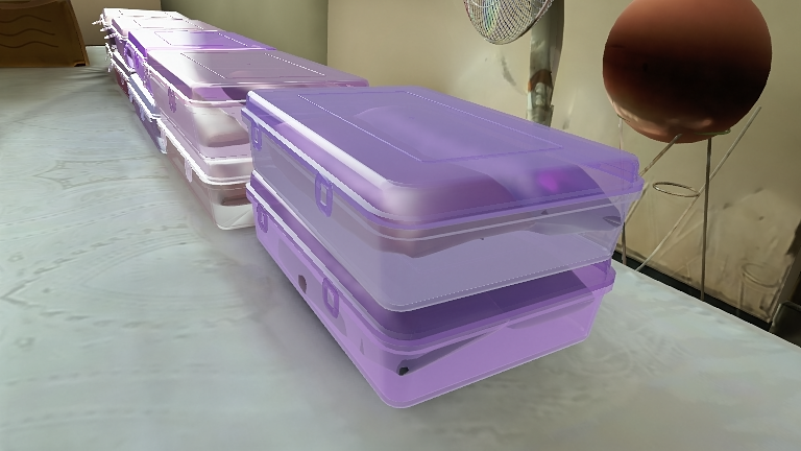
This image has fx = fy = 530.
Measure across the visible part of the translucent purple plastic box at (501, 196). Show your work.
True size: about 12.7 cm
Edges: (283, 201), (641, 193)
Size in pixels = sqrt((641 - 283)^2 + (201 - 193)^2) = 358 px
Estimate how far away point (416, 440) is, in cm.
15.7
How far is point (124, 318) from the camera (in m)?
0.205
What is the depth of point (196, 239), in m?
0.272
